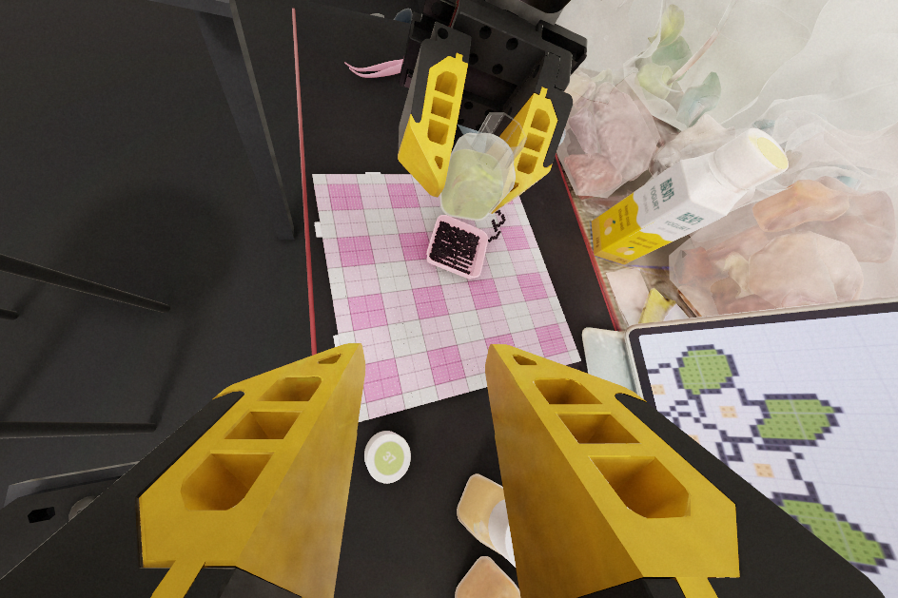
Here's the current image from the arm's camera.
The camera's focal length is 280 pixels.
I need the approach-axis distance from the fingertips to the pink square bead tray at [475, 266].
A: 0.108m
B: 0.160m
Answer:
B: 0.160m
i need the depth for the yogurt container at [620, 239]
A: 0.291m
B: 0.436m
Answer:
A: 0.291m
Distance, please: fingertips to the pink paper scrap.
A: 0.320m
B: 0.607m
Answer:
A: 0.320m
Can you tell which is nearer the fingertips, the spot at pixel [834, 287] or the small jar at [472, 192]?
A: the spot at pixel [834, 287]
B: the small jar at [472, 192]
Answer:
B: the small jar at [472, 192]
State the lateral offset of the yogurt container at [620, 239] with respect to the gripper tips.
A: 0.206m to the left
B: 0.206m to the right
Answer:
B: 0.206m to the right
